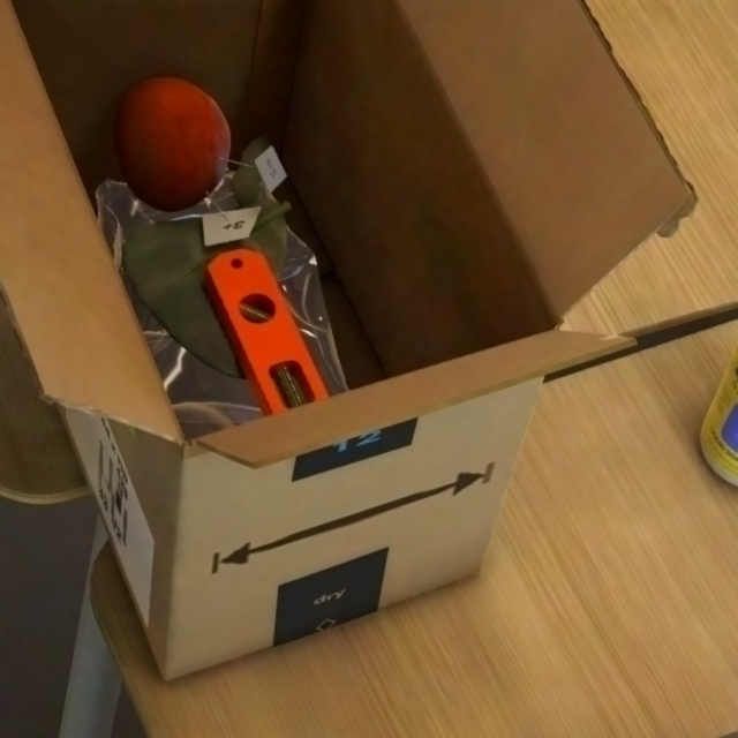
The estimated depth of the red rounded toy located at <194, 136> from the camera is 1.4 m.
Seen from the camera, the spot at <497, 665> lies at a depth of 1.4 m.
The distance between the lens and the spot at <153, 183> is 1.4 m.
